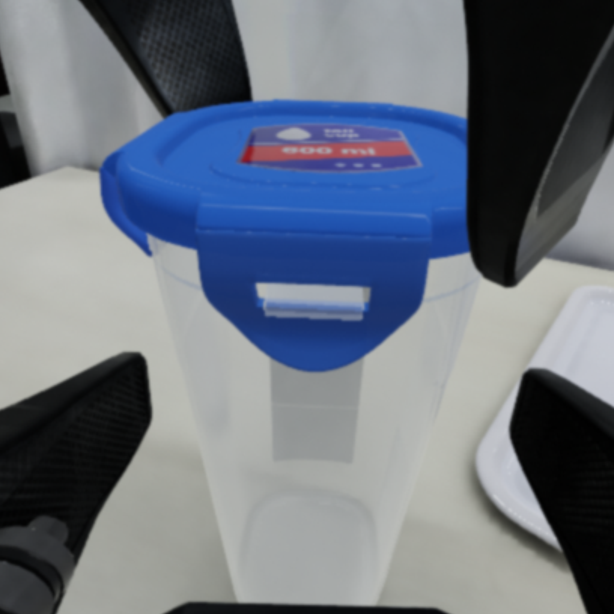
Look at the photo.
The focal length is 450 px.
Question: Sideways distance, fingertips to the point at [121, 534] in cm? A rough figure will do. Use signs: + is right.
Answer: -9

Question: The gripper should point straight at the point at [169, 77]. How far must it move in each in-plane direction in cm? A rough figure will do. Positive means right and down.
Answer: -4, -8

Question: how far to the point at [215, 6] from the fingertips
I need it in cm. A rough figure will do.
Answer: 10

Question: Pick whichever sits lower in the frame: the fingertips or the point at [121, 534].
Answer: the point at [121, 534]

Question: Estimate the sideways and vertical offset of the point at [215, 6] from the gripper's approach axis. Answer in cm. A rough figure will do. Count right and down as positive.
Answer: -3, -9

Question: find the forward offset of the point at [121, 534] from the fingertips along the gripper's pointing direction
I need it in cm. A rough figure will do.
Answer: 4

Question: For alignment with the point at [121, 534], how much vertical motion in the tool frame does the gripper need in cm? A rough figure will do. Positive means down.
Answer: 10

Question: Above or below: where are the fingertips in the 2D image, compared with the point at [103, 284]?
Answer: below

